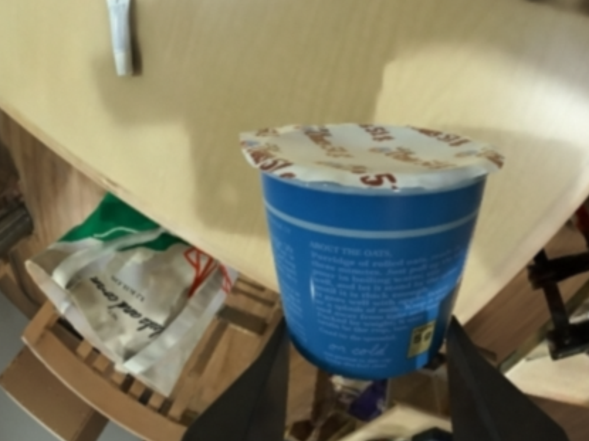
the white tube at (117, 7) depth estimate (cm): 25.2
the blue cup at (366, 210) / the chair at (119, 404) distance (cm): 76.7
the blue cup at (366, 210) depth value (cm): 10.1
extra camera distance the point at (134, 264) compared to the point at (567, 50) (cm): 49.2
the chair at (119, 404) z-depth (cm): 65.2
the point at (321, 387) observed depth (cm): 159.7
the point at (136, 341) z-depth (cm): 62.4
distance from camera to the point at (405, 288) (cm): 11.3
